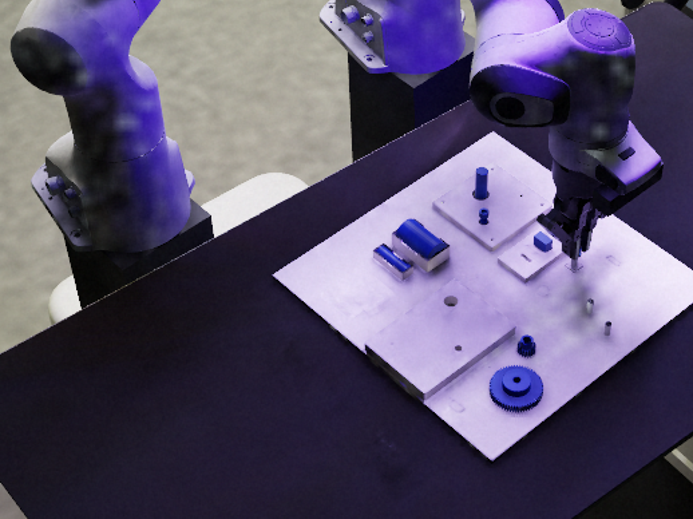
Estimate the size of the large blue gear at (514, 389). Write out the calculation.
Actual size ≈ 6.1 cm
Edges: (489, 389), (542, 389)
Apparent size = 542 − 489 = 53 px
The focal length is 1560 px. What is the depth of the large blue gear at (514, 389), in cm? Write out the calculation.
Depth = focal length × actual size / apparent size = 1560 × 6.1 / 53 = 179.5 cm
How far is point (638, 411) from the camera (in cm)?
178.6
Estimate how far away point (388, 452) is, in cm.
174.4
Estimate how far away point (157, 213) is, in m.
1.938
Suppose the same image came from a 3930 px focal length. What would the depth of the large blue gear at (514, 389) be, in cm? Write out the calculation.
Depth = focal length × actual size / apparent size = 3930 × 6.1 / 53 = 452.3 cm
